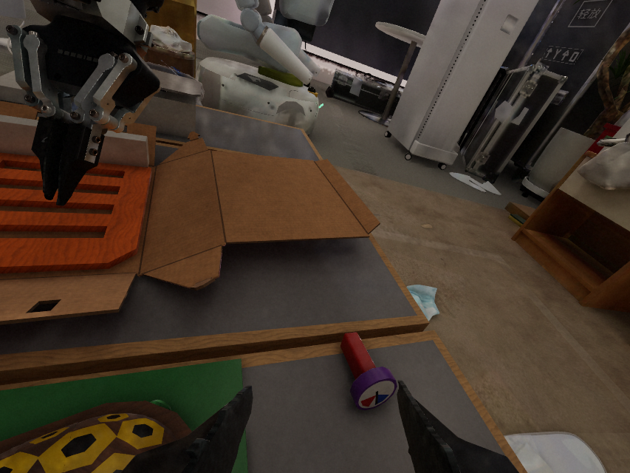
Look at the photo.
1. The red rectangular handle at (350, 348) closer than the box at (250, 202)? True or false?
true
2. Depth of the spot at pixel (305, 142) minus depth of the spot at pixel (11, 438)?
0.601 m
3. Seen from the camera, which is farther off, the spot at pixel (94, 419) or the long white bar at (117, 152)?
the long white bar at (117, 152)
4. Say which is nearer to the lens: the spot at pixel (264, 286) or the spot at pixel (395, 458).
the spot at pixel (395, 458)
